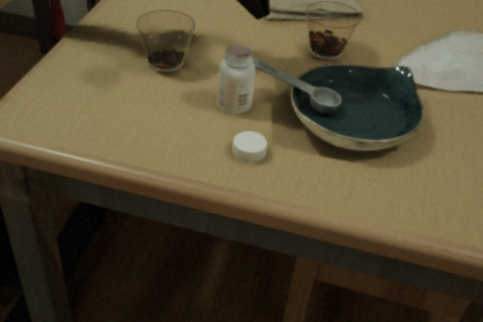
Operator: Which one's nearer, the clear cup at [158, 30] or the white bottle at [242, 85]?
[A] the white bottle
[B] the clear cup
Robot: A
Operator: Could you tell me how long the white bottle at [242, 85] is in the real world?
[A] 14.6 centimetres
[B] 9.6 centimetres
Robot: B
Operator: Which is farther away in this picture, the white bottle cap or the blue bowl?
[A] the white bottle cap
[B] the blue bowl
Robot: B
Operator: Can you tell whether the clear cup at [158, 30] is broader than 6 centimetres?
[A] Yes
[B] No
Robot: A
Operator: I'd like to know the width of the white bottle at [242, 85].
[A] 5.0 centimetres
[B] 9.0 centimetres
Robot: A
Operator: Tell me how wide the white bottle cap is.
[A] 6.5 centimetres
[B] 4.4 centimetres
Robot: B
